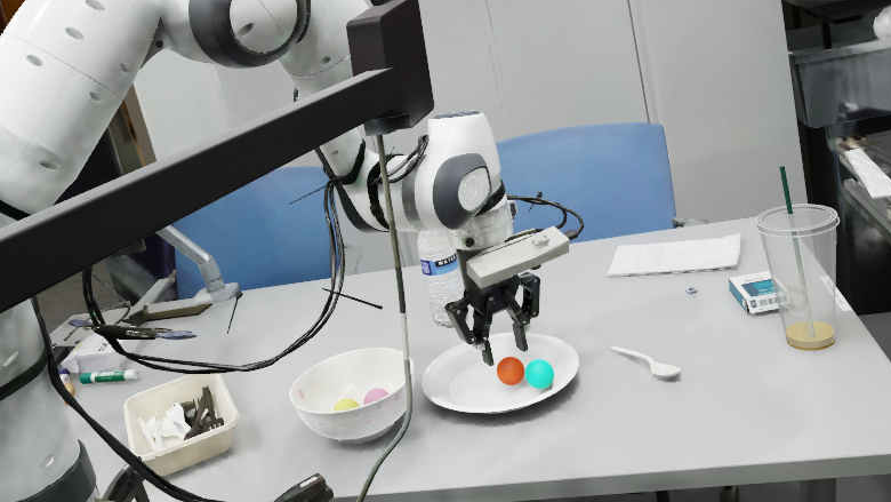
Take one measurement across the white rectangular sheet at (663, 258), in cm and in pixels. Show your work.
Actual size ≈ 21.6 cm
Opposite edges: (611, 264), (740, 251)
Size in pixels = √((740 − 611)² + (264 − 251)²) = 130 px
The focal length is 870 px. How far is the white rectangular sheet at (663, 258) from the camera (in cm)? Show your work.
Depth = focal length × actual size ÷ size in pixels = 870 × 21.6 ÷ 130 = 144.6 cm
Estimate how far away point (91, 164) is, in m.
1.719
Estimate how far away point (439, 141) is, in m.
1.080
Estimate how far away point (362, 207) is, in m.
1.092
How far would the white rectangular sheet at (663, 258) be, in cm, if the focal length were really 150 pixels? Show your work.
Depth = focal length × actual size ÷ size in pixels = 150 × 21.6 ÷ 130 = 24.9 cm
